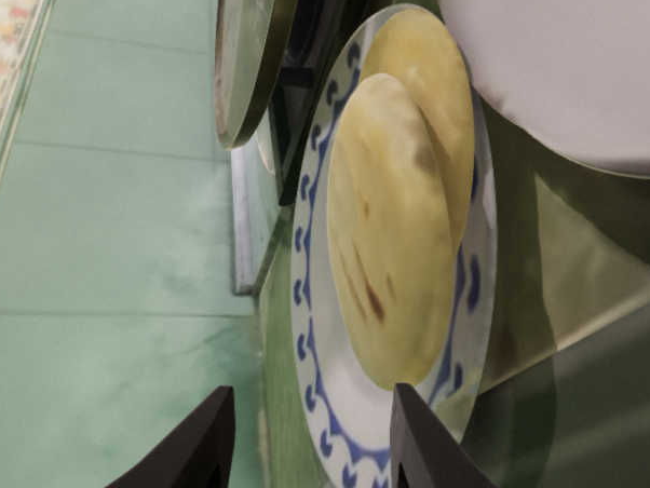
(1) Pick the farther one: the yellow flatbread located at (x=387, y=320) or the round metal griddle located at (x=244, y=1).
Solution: The round metal griddle
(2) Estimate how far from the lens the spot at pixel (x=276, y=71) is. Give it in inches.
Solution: 12.1 inches
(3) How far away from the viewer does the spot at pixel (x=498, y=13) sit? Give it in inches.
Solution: 6.1 inches
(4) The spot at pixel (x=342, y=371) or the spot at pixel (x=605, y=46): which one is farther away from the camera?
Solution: The spot at pixel (x=342, y=371)
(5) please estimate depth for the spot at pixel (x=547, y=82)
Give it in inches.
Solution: 5.2 inches
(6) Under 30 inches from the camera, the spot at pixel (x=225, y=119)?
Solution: Yes
